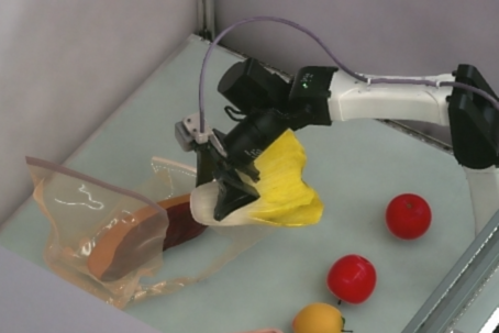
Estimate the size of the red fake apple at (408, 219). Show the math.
True span ≈ 7.7 cm
Edges: (408, 193), (408, 240)
Span in the image = 240 - 193 = 47 px
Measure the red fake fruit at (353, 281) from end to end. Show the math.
True span ≈ 7.8 cm
Edges: (339, 258), (365, 301)
Span in the image = sqrt((365 - 339)^2 + (301 - 258)^2) = 50 px
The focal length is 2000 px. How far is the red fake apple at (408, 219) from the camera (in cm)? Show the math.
Distance from the camera = focal length * true span / span in the image = 2000 * 7.7 / 47 = 327.7 cm
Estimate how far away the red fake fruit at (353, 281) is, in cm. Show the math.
Distance from the camera = focal length * true span / span in the image = 2000 * 7.8 / 50 = 312.0 cm
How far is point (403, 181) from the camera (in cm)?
334.6
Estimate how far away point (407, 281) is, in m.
3.205
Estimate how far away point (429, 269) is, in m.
3.221
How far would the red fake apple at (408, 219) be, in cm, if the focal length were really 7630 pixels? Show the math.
Distance from the camera = focal length * true span / span in the image = 7630 * 7.7 / 47 = 1250.0 cm
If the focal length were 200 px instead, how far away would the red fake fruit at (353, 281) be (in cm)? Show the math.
Distance from the camera = focal length * true span / span in the image = 200 * 7.8 / 50 = 31.2 cm
